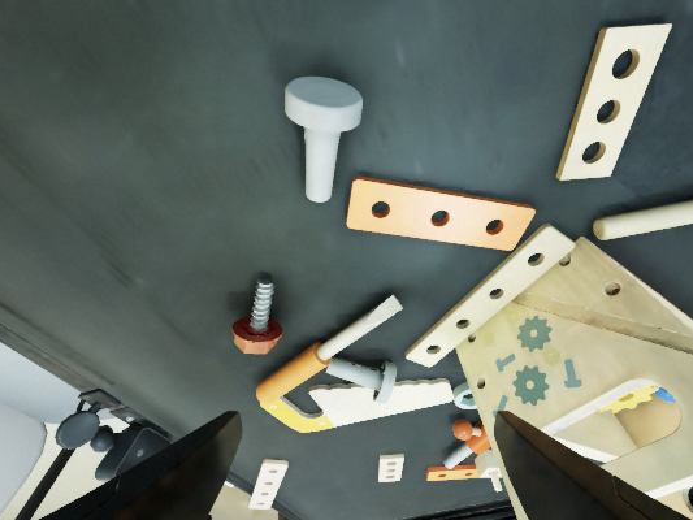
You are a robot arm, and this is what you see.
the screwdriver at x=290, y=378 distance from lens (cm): 25.7
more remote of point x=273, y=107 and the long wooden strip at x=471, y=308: long wooden strip at x=471, y=308
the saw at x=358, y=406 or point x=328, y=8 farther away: saw at x=358, y=406
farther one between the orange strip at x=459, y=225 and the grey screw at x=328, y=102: orange strip
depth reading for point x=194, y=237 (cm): 20.1
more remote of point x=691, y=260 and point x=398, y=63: point x=691, y=260
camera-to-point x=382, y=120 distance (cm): 15.9
